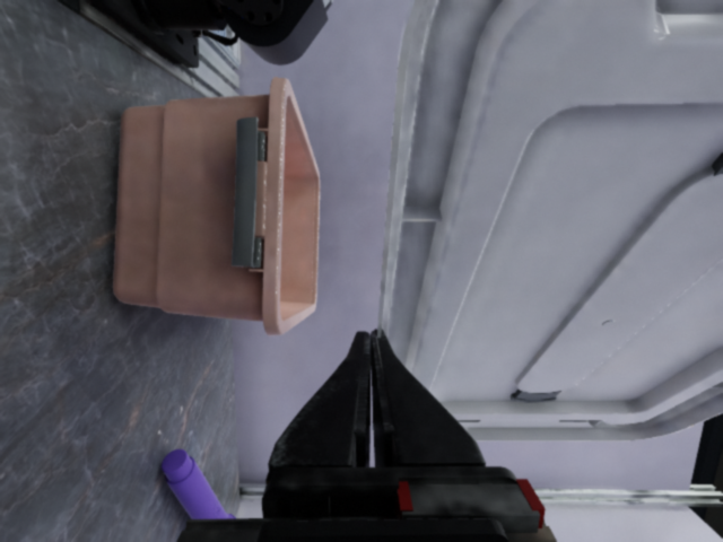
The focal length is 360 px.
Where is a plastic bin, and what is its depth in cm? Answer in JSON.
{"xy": [252, 204], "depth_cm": 24.6}
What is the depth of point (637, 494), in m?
0.741
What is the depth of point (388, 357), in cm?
13.3
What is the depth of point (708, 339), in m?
0.182
